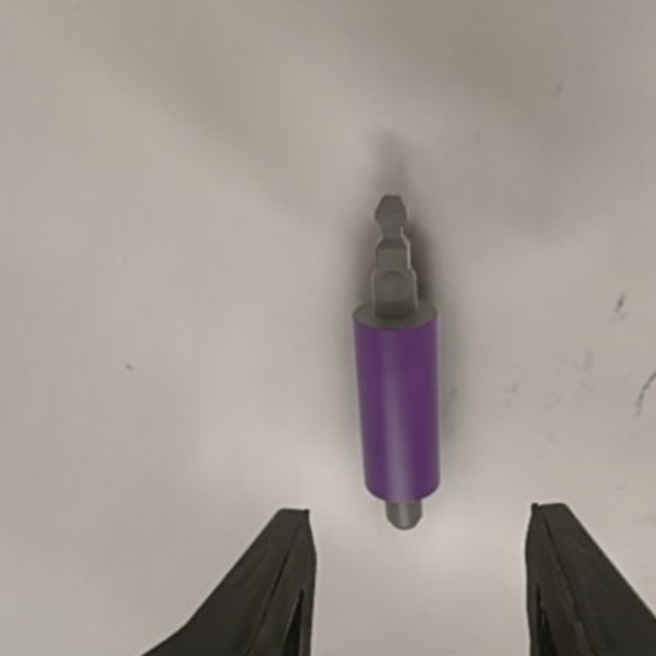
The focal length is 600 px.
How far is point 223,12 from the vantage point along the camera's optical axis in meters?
0.116

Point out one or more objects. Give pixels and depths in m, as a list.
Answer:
- purple cylinder (397,347): 0.118 m

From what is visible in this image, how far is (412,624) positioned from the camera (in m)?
0.177

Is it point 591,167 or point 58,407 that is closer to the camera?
point 591,167

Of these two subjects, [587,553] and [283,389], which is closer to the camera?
[587,553]

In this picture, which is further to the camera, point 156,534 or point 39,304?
point 156,534

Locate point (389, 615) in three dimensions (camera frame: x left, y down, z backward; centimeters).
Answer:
(-1.5, 9.2, -17.7)

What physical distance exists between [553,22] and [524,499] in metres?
0.119

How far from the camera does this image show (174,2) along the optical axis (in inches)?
4.59

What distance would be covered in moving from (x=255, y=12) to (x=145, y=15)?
2.7 centimetres

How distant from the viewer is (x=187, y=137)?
12.8cm

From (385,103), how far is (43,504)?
168 millimetres

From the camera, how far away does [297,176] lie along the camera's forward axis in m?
0.127

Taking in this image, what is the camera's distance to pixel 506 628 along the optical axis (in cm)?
17.4

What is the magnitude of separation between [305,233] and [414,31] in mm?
50

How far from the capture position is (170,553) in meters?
0.181

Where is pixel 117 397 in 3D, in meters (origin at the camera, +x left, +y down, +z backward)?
(0.058, 0.021, -0.160)

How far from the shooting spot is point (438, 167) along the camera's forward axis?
0.121 m
